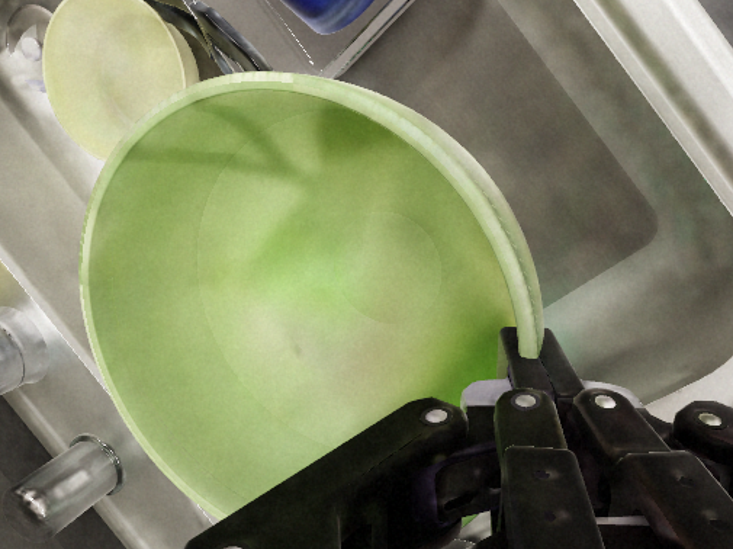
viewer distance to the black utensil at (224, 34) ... 0.359 metres.
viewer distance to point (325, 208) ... 0.240 metres.
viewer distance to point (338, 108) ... 0.193 metres.
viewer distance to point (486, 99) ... 0.384 metres.
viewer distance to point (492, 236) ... 0.138 metres.
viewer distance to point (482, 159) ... 0.397 metres.
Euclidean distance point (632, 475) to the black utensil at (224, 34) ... 0.338 metres.
